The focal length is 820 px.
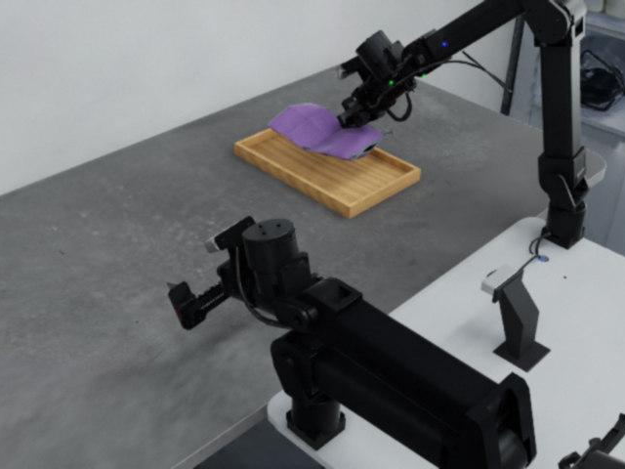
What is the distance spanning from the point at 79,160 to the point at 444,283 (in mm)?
764

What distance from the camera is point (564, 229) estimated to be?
1.389m

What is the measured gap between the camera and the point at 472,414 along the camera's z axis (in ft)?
2.603

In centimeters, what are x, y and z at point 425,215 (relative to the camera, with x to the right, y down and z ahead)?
(20.6, -3.5, 149.4)

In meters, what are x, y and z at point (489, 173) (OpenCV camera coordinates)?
(0.351, -0.121, 1.623)

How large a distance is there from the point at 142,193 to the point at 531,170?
76.6 centimetres

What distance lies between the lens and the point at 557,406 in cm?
111.0

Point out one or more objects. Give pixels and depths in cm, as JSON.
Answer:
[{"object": "wooden tray wall", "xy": [399, 183], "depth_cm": 154.8}]

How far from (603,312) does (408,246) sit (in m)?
0.333

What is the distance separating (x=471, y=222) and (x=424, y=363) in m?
0.666

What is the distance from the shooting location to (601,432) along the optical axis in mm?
1075

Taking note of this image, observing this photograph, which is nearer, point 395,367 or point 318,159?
point 395,367

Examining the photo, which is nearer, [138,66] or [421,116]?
[138,66]

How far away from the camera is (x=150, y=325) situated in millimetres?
1229

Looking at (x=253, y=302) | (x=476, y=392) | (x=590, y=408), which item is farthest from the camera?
(x=590, y=408)

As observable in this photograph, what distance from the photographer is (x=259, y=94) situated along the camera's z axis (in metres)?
1.887

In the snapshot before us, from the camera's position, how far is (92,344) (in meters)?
1.193

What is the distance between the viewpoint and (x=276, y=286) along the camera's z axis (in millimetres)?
972
